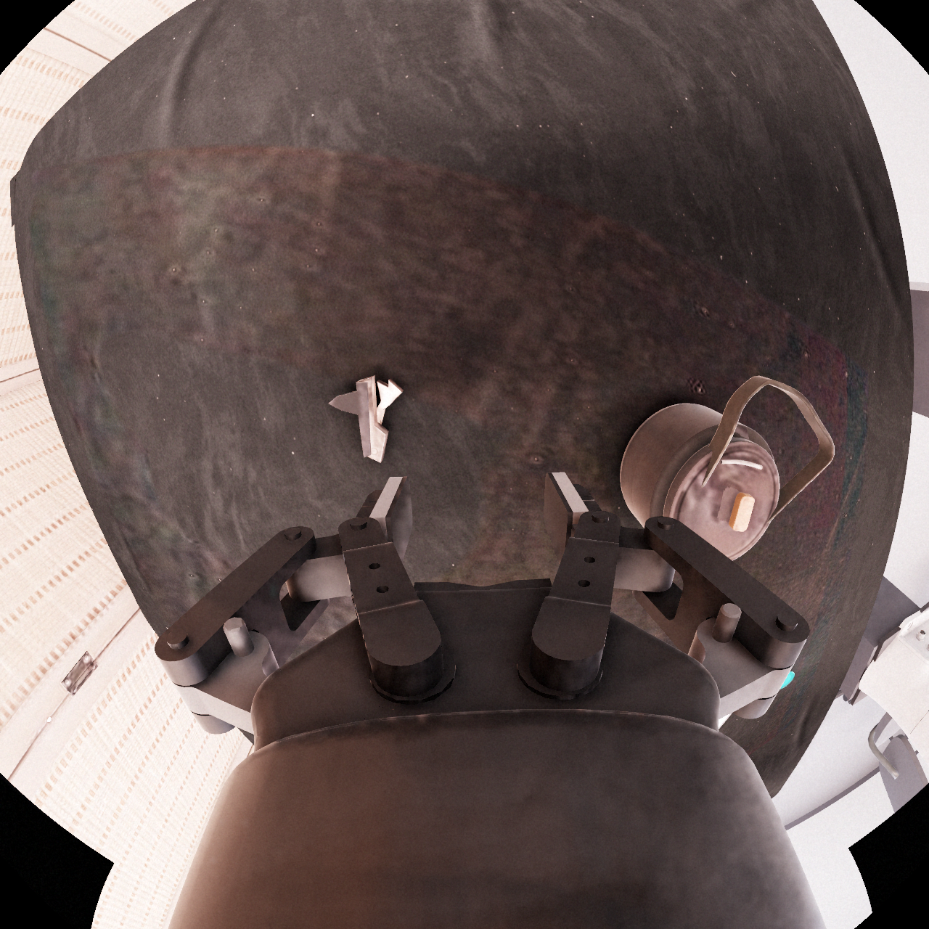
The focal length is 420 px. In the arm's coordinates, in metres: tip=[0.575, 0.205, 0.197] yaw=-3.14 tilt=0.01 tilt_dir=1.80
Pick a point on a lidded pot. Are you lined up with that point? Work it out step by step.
Lidded pot: pixel (645, 464)
Going straight down, the gripper lands at: (474, 426)
Gap right in the picture ≈ 0.099 m
Gap up in the picture ≈ -0.012 m
Picture right, in the arm's axes = (cos(yaw), sin(yaw)) = (cos(-3.14), sin(-3.14)) = (-1.000, -0.002)
Picture up, in the arm's axes = (-sin(yaw), cos(yaw)) = (0.002, -1.000)
Move = gap right · picture right + gap up · picture up = 0.099 · (-1.000, -0.002) + (-0.012) · (0.002, -1.000) = (-0.099, 0.012) m
Goal = tip + move = (0.575, 0.205) + (-0.099, 0.012) = (0.476, 0.217) m
Distance to move = √((-0.099)² + 0.012²) = 0.100 m
Lined up (within 0.02 m)? 0.100 ≥ 0.02, so no
